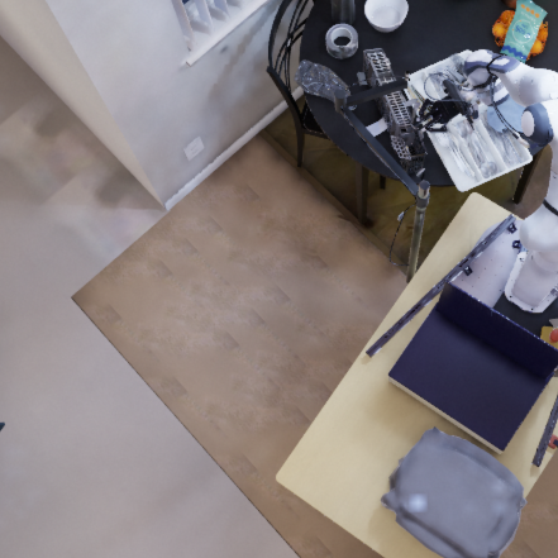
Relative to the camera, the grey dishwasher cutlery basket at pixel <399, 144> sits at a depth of 3.24 metres.
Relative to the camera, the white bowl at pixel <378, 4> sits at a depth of 3.49 metres.
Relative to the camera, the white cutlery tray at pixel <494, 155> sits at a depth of 3.26 metres.
